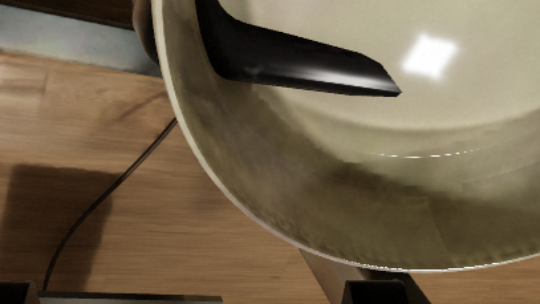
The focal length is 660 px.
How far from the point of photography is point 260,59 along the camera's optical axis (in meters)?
0.261

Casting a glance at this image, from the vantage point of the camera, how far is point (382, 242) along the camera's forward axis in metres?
0.307

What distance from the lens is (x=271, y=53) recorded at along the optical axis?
0.262 metres

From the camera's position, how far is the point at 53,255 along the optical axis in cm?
143.4

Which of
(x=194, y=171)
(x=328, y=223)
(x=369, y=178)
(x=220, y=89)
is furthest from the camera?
(x=194, y=171)

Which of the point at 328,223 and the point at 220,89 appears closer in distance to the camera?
the point at 220,89

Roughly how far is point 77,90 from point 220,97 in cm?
104.5

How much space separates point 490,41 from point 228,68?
0.117 m

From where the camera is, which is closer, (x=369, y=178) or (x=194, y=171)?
(x=369, y=178)

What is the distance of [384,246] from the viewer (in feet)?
1.001

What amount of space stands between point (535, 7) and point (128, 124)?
1.111 meters

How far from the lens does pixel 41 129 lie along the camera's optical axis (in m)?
1.260

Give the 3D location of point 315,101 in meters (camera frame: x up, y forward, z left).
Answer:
(0.022, 0.288, -0.019)

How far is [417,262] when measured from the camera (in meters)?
0.305

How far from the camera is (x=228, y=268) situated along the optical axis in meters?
1.664

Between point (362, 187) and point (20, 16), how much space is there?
85.5 centimetres

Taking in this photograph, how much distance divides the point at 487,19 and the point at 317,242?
117 millimetres

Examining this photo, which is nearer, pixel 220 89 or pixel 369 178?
pixel 220 89

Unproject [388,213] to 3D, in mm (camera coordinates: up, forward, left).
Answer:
(-29, 319, -55)

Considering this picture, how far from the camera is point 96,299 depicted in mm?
1080

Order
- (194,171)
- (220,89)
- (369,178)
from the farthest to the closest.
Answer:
(194,171)
(369,178)
(220,89)

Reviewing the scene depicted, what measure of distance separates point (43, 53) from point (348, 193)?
2.868ft

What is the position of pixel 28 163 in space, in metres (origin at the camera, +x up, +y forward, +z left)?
(-0.024, 1.291, 0.483)
